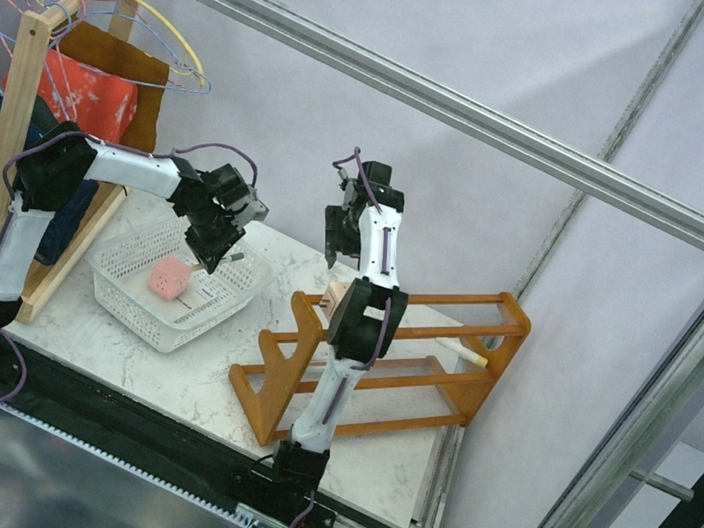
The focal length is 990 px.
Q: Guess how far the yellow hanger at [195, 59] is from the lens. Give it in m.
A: 2.00 meters
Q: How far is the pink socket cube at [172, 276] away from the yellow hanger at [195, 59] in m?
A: 0.44 meters
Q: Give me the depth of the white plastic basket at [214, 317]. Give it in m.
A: 1.92 meters
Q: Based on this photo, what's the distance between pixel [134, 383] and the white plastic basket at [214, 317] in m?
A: 0.20 meters
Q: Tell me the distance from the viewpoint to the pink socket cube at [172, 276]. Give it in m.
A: 2.03 meters
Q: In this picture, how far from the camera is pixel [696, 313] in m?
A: 1.31 meters
